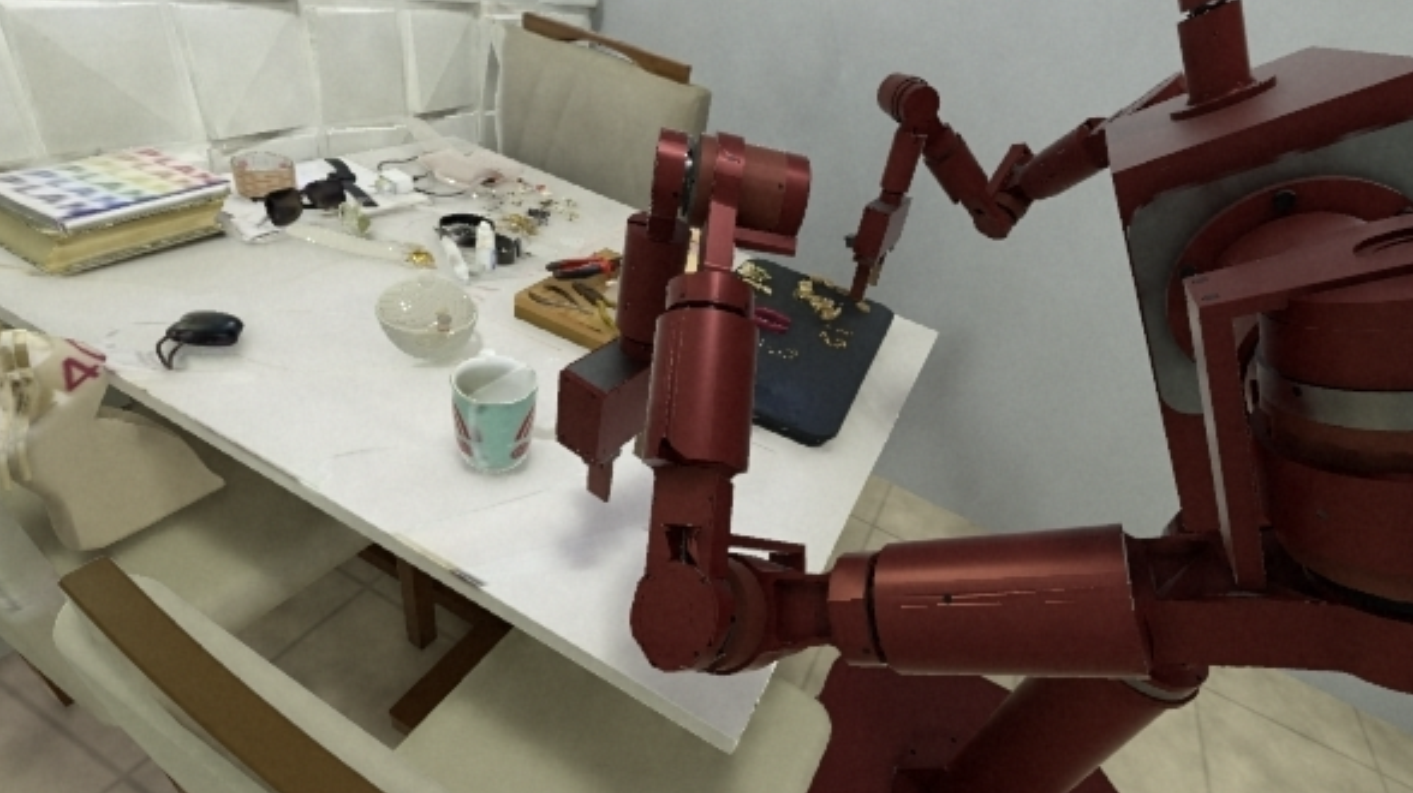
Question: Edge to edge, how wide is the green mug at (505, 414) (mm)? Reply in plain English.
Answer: The green mug at (505, 414) measures 79 millimetres across.

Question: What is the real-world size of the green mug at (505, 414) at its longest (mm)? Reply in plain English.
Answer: The maximum extent of the green mug at (505, 414) is roughly 126 millimetres.

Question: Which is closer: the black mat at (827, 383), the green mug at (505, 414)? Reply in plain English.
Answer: The nearer to the camera, of the black mat at (827, 383) and the green mug at (505, 414), is the green mug.

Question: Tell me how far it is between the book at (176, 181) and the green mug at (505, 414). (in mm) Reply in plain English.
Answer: From the book at (176, 181) to the green mug at (505, 414) it is 667 millimetres.

